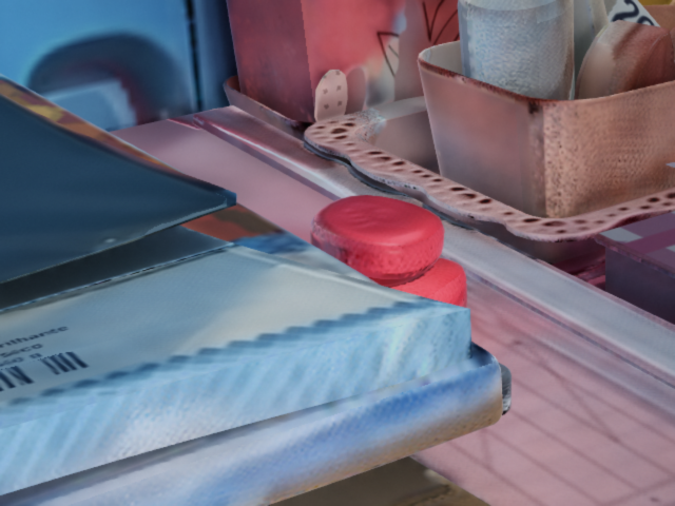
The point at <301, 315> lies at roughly 298 mm from the camera.
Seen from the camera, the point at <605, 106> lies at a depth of 465 mm.
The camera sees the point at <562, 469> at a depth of 347 mm.
